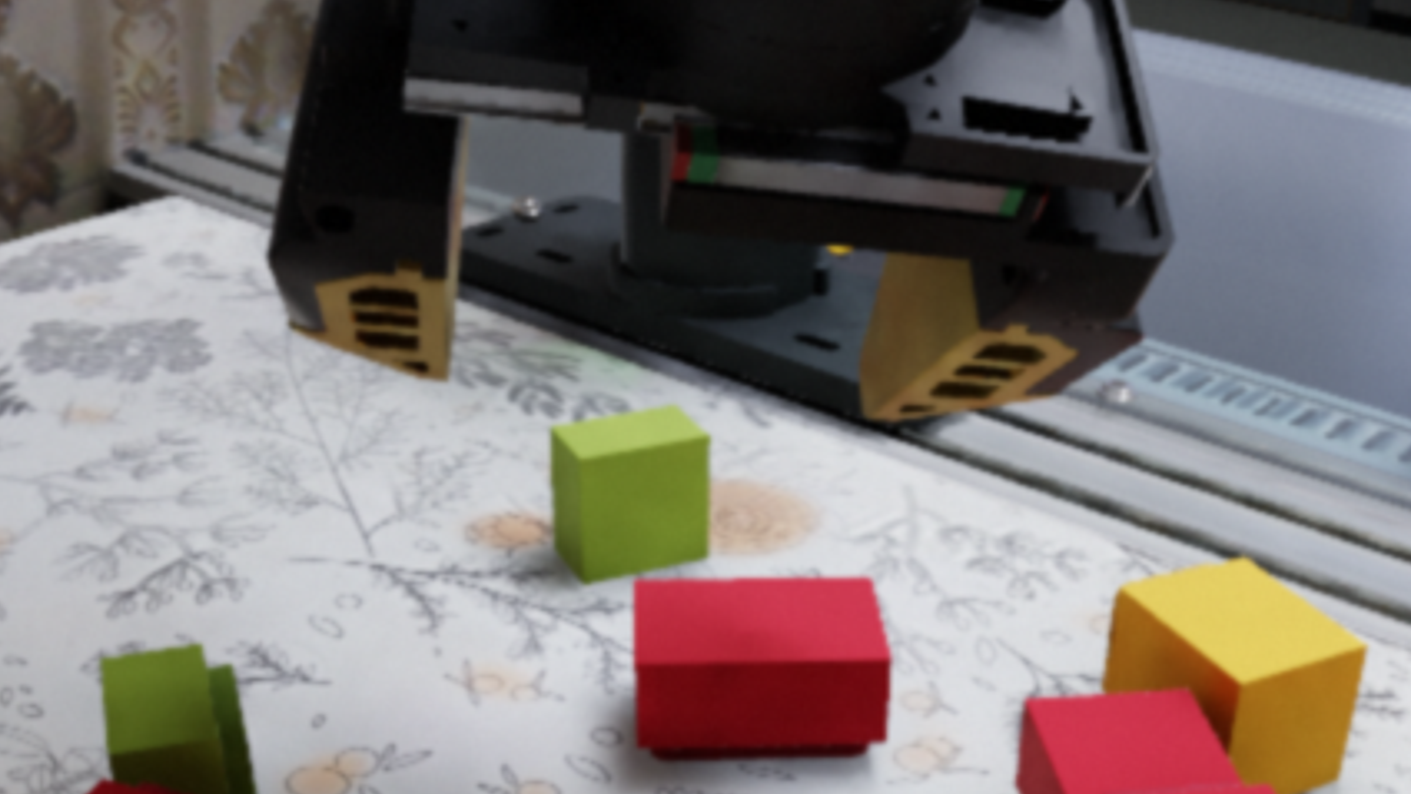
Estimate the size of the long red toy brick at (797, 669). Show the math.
Physical size ~ 4.7 cm
Opposite edges: (634, 669), (888, 669)
Size in the image = 888 - 634 = 254 px
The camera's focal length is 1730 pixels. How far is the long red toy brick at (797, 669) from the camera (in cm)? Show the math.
Distance = focal length * physical size / size in the image = 1730 * 4.7 / 254 = 32.0 cm
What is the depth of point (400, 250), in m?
0.226
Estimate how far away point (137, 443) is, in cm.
43.5
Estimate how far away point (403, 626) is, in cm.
36.3
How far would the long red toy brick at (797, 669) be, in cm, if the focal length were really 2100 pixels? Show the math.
Distance = focal length * physical size / size in the image = 2100 * 4.7 / 254 = 38.9 cm
